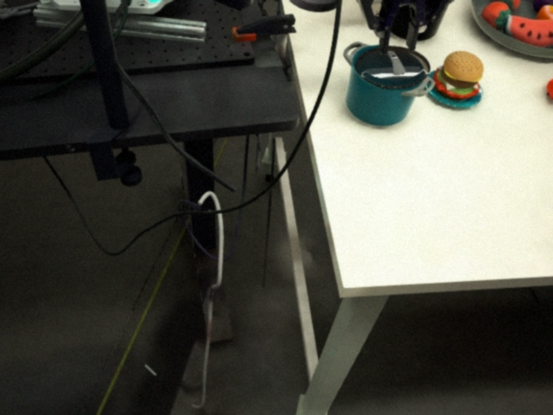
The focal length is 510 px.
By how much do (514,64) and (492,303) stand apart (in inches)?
31.79

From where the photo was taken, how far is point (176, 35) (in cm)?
82.4

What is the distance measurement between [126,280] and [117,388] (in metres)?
0.309

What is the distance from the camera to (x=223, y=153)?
1.798m

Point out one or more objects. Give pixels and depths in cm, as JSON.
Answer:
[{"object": "lid", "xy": [407, 75], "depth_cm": 75.2}, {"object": "teal pot", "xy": [386, 113], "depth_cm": 78.6}, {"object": "small teal plate", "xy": [478, 98], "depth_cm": 86.7}, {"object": "toy hamburger", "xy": [458, 64], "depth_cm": 83.0}]

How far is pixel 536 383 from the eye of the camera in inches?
54.01

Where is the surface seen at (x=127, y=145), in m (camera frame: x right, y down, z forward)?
(-0.209, -0.087, 0.716)

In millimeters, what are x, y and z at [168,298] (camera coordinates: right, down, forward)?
(-307, 258, 1442)

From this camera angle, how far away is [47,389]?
1268 mm

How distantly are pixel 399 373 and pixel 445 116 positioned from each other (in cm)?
78.6

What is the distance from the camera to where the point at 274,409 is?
1280mm

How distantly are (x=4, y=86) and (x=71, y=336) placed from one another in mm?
813

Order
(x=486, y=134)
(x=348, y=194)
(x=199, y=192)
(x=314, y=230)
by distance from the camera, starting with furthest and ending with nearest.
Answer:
(x=314, y=230) → (x=199, y=192) → (x=486, y=134) → (x=348, y=194)

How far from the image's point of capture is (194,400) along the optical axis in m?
1.278

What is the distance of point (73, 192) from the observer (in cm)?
164.5

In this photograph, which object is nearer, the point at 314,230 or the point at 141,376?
the point at 141,376

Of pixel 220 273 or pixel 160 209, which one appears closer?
pixel 220 273

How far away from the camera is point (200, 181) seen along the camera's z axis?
1.211 metres
